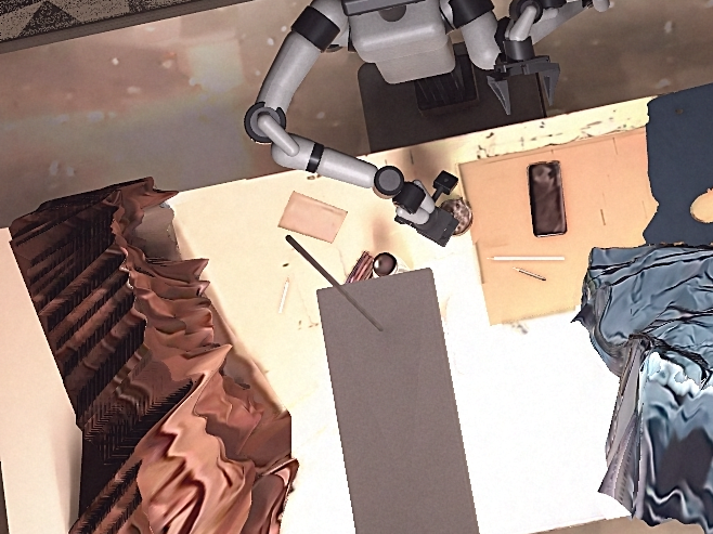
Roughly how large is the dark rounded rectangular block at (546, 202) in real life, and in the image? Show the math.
Real size ~ 16.8 cm
Edges: (542, 163), (550, 236)
Size in pixels = sqrt((550 - 542)**2 + (236 - 163)**2) = 73 px
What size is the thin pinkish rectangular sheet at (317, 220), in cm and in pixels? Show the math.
Real size ~ 13.6 cm
Edges: (285, 208), (339, 229)
Size in pixels = sqrt((339 - 285)**2 + (229 - 208)**2) = 58 px
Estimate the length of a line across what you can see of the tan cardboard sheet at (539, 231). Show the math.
Real size ~ 42.2 cm
Edges: (472, 244), (656, 209)
Size in pixels = sqrt((656 - 472)**2 + (244 - 209)**2) = 187 px
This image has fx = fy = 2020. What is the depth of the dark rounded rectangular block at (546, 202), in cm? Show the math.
Depth = focal length * real size / size in pixels = 2020 * 16.8 / 73 = 464.9 cm
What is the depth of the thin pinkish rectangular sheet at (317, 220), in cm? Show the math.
Depth = focal length * real size / size in pixels = 2020 * 13.6 / 58 = 473.7 cm
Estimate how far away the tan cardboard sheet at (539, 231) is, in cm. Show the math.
Depth = focal length * real size / size in pixels = 2020 * 42.2 / 187 = 455.9 cm
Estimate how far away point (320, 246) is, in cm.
463.3
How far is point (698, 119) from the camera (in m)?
4.556
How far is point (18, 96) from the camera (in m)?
5.792
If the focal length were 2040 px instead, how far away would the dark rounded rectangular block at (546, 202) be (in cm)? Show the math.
Depth = focal length * real size / size in pixels = 2040 * 16.8 / 73 = 469.5 cm
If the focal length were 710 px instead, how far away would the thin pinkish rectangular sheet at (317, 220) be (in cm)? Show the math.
Depth = focal length * real size / size in pixels = 710 * 13.6 / 58 = 166.5 cm
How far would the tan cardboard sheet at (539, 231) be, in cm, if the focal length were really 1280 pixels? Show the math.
Depth = focal length * real size / size in pixels = 1280 * 42.2 / 187 = 288.9 cm
